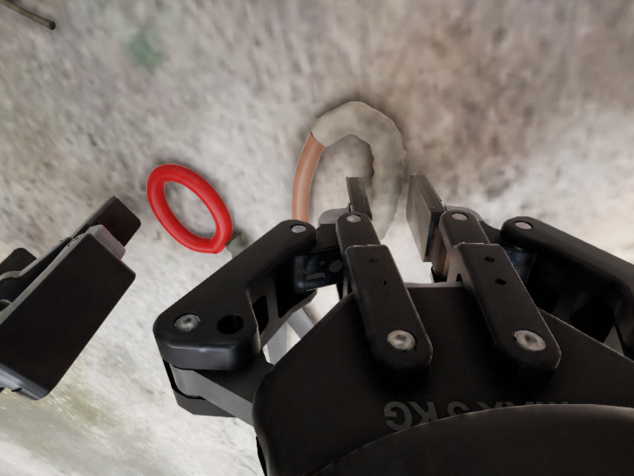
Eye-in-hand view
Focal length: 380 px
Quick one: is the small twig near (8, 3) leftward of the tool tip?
yep
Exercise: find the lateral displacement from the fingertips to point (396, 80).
right: 2 millimeters
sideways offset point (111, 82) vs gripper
left: 128 millimeters
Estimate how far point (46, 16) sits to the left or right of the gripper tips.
left: 151 millimeters
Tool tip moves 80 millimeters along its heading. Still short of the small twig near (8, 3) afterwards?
nope
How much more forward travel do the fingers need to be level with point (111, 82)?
37 millimeters
